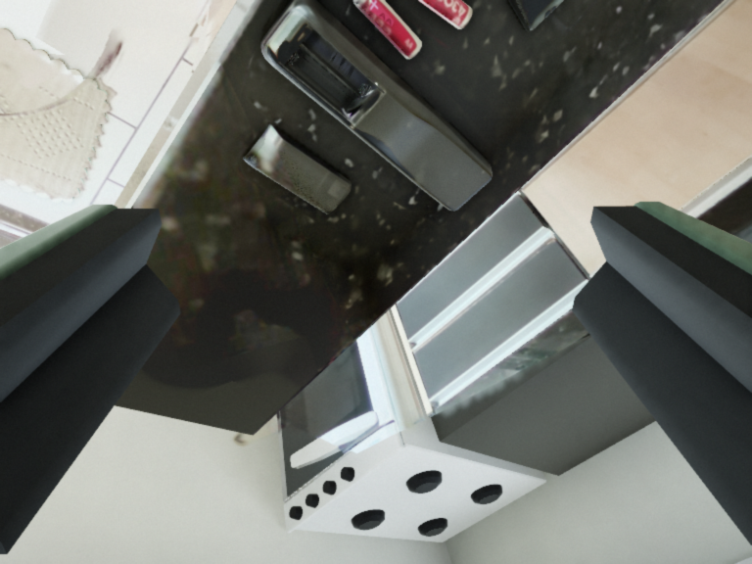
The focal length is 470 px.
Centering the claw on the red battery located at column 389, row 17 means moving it 10 mm to the right and 53 mm up.
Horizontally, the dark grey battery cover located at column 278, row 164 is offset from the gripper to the left.
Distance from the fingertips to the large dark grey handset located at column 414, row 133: 256 mm.
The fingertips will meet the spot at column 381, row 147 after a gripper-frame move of 6 mm to the right, 27 mm down and 247 mm forward.
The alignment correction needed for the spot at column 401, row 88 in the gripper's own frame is 20 mm to the right and 11 mm up.
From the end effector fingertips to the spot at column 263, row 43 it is 243 mm.
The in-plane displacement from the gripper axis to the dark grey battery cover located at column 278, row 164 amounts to 69 mm to the left and 40 mm down.
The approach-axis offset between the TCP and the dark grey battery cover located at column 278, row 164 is 252 mm.
